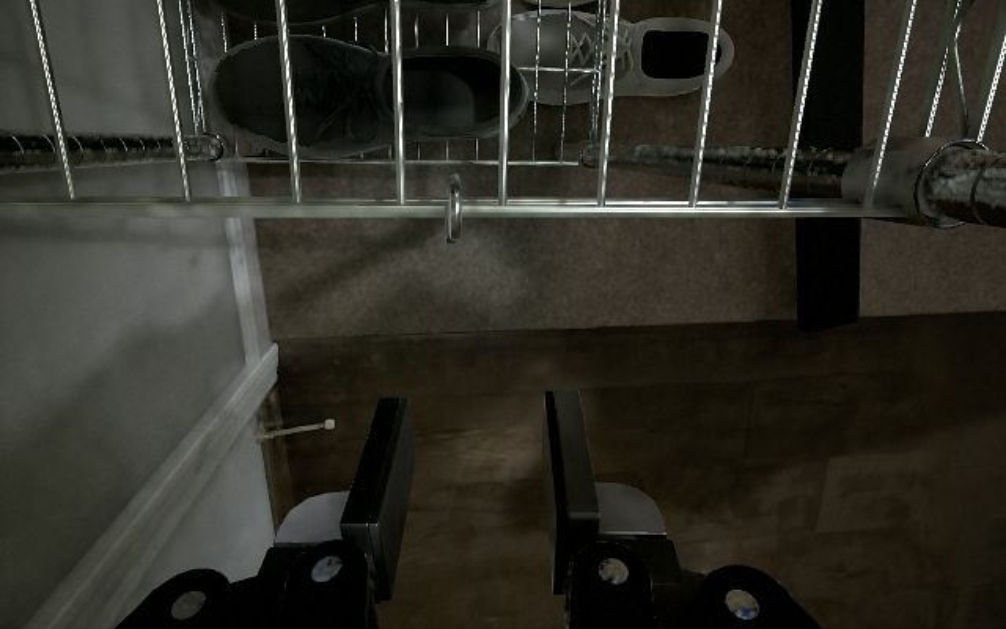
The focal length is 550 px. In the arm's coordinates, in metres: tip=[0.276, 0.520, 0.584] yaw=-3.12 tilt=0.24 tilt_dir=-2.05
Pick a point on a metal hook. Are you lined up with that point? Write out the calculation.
Metal hook: pixel (456, 224)
Spot straight below the gripper: (443, 193)
Offset right in the image ≈ -0.003 m
Offset up in the image ≈ 0.041 m (as if seen from straight overhead; perspective puts the point's pixel below the landing spot)
Image right, in the arm's axes = (cos(yaw), sin(yaw)) = (cos(-3.12), sin(-3.12)) = (-1.000, -0.022)
Image up, in the arm's axes = (-sin(yaw), cos(yaw)) = (0.022, -1.000)
Move = offset right × image right + offset up × image up = -0.003 × (-1.000, -0.022) + 0.041 × (0.022, -1.000) = (0.004, -0.041) m
New position = tip + move = (0.276, 0.520) + (0.004, -0.041) = (0.280, 0.479) m
Distance to move = √(0.004² + (-0.041)²) = 0.041 m
Lined up (within 0.02 m)? 0.041 ≥ 0.02, so no
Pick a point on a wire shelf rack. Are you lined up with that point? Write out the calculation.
Wire shelf rack: pixel (964, 192)
Spot straight below the gripper: (443, 193)
Offset right in the image ≈ 0.145 m
Offset up in the image ≈ 0.049 m
Image right, in the arm's axes = (cos(yaw), sin(yaw)) = (cos(-3.12), sin(-3.12)) = (-1.000, -0.022)
Image up, in the arm's axes = (-sin(yaw), cos(yaw)) = (0.022, -1.000)
Move = offset right × image right + offset up × image up = 0.145 × (-1.000, -0.022) + 0.049 × (0.022, -1.000) = (-0.144, -0.052) m
New position = tip + move = (0.276, 0.520) + (-0.144, -0.052) = (0.132, 0.468) m
Distance to move = √((-0.144)² + (-0.052)²) = 0.153 m
Lined up (within 0.02 m)? 0.153 ≥ 0.02, so no
